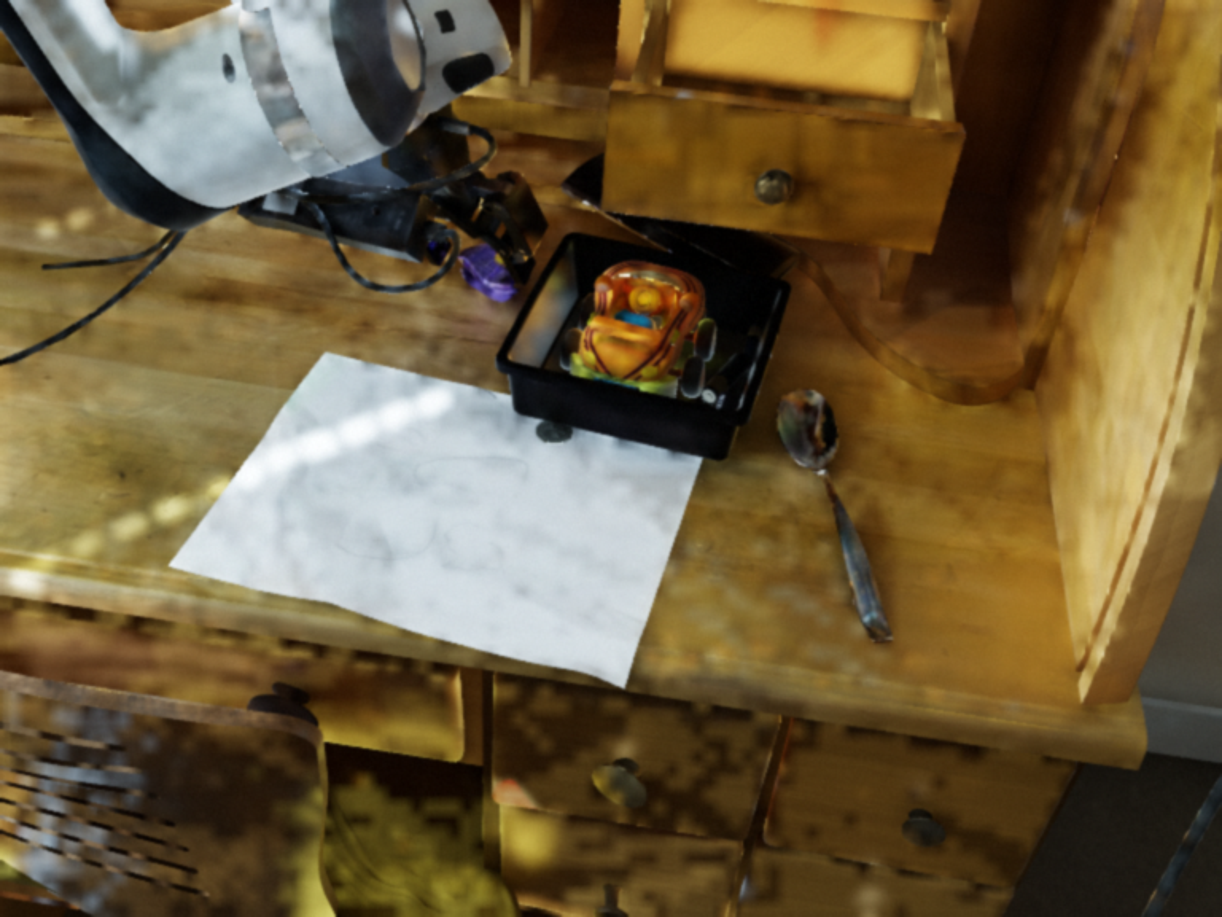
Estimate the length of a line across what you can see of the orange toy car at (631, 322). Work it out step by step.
True size ≈ 9.8 cm
Edges: (580, 311), (715, 342)
Apparent size = sqrt((715 - 580)^2 + (342 - 311)^2) = 139 px
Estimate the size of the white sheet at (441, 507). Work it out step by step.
True size ≈ 27.7 cm
Edges: (249, 456), (665, 568)
Apparent size = sqrt((665 - 249)^2 + (568 - 456)^2) = 431 px
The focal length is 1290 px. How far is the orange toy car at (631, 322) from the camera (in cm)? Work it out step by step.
Distance = focal length * true size / apparent size = 1290 * 9.8 / 139 = 90.9 cm
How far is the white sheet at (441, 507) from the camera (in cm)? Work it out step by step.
Distance = focal length * true size / apparent size = 1290 * 27.7 / 431 = 82.9 cm
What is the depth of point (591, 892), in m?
0.945
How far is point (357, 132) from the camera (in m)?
0.662
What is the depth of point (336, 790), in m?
1.007
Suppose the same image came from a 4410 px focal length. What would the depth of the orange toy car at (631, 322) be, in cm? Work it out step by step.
Distance = focal length * true size / apparent size = 4410 * 9.8 / 139 = 310.9 cm
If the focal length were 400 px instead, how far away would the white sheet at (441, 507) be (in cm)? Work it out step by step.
Distance = focal length * true size / apparent size = 400 * 27.7 / 431 = 25.7 cm
